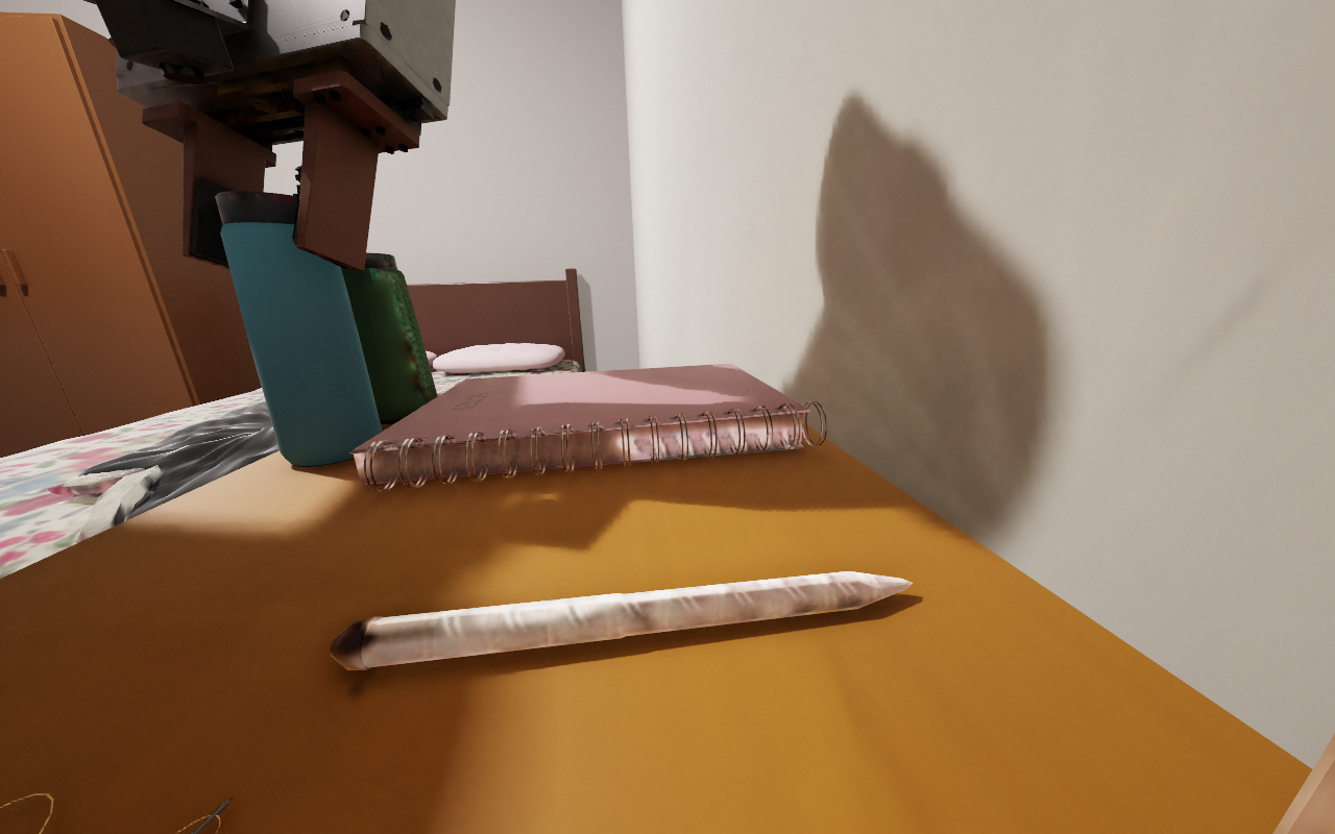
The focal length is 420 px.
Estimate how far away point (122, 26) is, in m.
0.148
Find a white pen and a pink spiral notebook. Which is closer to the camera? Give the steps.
White pen: pixel (845, 586), depth ≈ 10.1 cm
Pink spiral notebook: pixel (522, 436), depth ≈ 18.2 cm
Compare the depths: 10.1 < 18.2
Closer to the camera: white pen
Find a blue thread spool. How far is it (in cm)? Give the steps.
Location: (293, 372)
Opposite edges: (265, 191), (336, 462)
Apparent size = √((336 − 265)² + (462 − 191)²) = 280 px
Physical size ≈ 12.2 cm
Depth = focal length × physical size / apparent size = 420 × 12.2 / 280 = 18.3 cm
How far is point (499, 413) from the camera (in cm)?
21.9
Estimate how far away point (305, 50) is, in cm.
16.5
